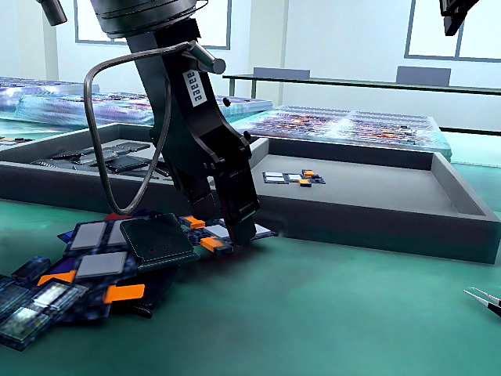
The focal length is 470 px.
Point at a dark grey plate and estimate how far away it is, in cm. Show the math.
Location: (132, 145)
Edges: (115, 145), (146, 148)
Size in the image = √((146 − 115)² + (148 − 145)²) = 31 px
Real size ≈ 4.4 cm
Depth = focal length × real size ÷ size in the image = 470 × 4.4 ÷ 31 = 66.7 cm
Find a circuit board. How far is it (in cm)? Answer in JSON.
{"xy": [41, 308], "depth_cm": 24.9}
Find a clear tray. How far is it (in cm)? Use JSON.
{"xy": [112, 115], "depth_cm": 81.7}
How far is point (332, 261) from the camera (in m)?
0.346
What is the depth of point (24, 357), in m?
0.220
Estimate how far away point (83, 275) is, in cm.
27.4
